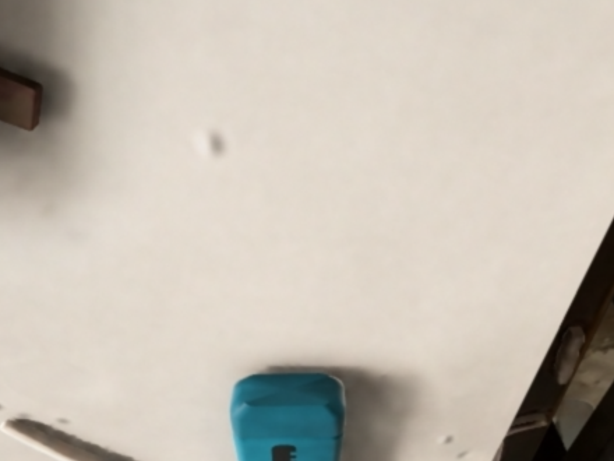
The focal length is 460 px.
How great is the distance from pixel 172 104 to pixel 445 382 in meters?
0.079

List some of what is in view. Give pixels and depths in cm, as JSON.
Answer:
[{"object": "reddish-brown rectangular block", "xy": [13, 106], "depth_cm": 5.6}, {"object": "blue utility knife", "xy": [272, 439], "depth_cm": 9.5}]

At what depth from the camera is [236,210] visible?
70 mm

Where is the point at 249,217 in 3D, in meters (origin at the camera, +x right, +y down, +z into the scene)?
(-0.009, -0.002, 0.070)

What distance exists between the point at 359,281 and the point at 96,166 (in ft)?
0.145

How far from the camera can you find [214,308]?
0.275 ft

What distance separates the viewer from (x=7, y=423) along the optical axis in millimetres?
106

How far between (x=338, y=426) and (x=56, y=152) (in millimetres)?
70

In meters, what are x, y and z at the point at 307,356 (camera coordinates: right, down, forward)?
(0.000, 0.025, 0.094)

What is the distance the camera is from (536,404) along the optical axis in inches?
5.70

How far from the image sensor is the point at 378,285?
0.263 feet

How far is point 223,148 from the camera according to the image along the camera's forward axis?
2.48 inches

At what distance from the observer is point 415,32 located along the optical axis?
0.174 ft

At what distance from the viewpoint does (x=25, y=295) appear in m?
0.081
